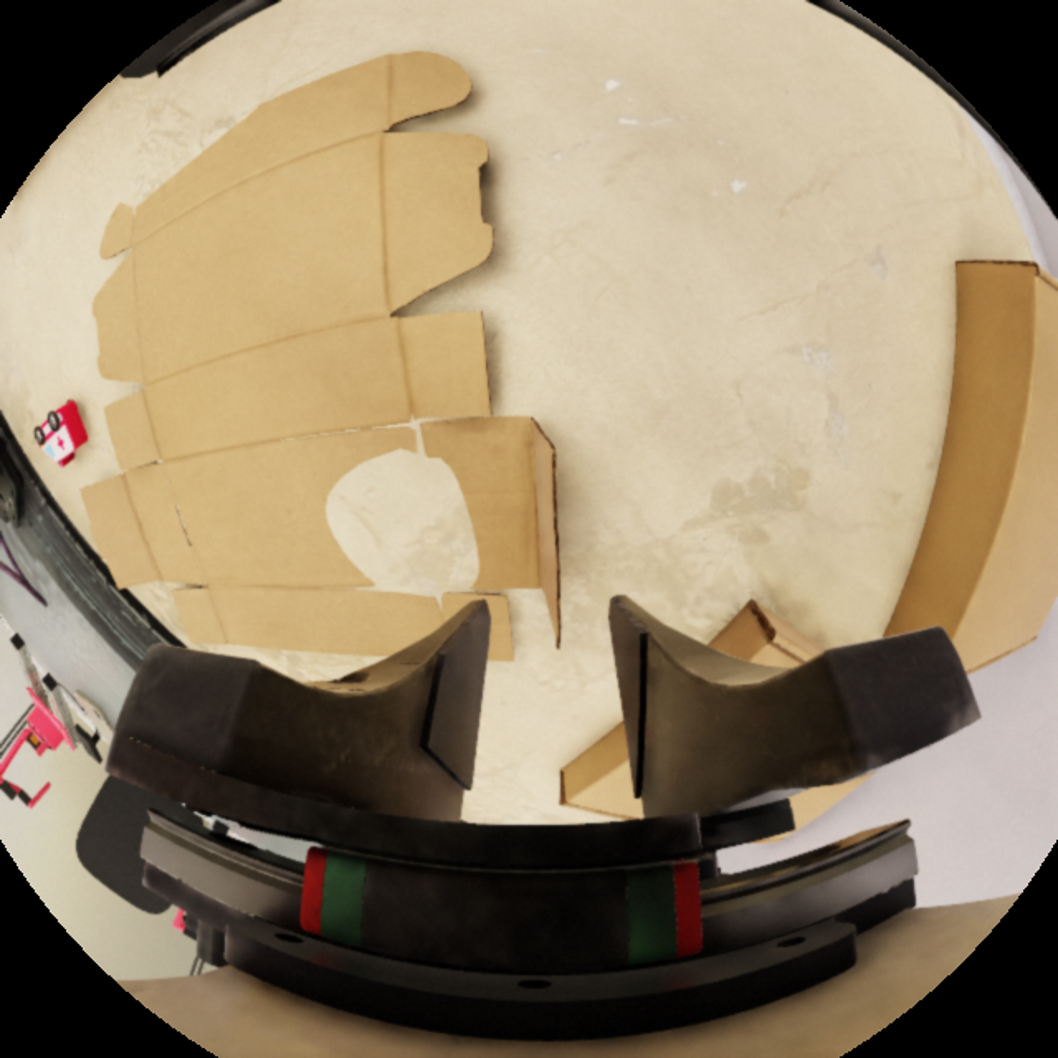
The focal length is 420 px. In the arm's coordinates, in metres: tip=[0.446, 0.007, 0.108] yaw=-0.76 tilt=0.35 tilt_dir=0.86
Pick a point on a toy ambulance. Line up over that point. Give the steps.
Toy ambulance: at (63, 435)
Where the gripper would land: (546, 540)
Gap right in the image ≈ -0.344 m
Gap up in the image ≈ 0.086 m
Image right, in the arm's axes = (cos(yaw), sin(yaw)) = (cos(-0.76), sin(-0.76)) = (0.725, -0.689)
Image up, in the arm's axes = (-sin(yaw), cos(yaw)) = (0.689, 0.725)
Move = gap right · image right + gap up · image up = -0.344 · (0.725, -0.689) + 0.086 · (0.689, 0.725) = (-0.190, 0.299) m
New position = tip + move = (0.446, 0.007) + (-0.190, 0.299) = (0.256, 0.306) m
Length of the move = √((-0.190)² + 0.299²) = 0.354 m
Lined up before moving (within 0.02 m)? 0.354 ≥ 0.02, so no
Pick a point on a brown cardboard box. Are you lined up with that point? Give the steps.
Brown cardboard box: at (321, 232)
Where the gripper would land: (546, 540)
Gap right in the image ≈ -0.093 m
Gap up in the image ≈ 0.142 m
Image right, in the arm's axes = (cos(yaw), sin(yaw)) = (cos(-0.76), sin(-0.76)) = (0.725, -0.689)
Image up, in the arm's axes = (-sin(yaw), cos(yaw)) = (0.689, 0.725)
Move = gap right · image right + gap up · image up = -0.093 · (0.725, -0.689) + 0.142 · (0.689, 0.725) = (0.030, 0.167) m
New position = tip + move = (0.446, 0.007) + (0.030, 0.167) = (0.476, 0.174) m
Length of the move = √(0.030² + 0.167²) = 0.170 m
Lined up (within 0.02 m)? 0.170 ≥ 0.02, so no
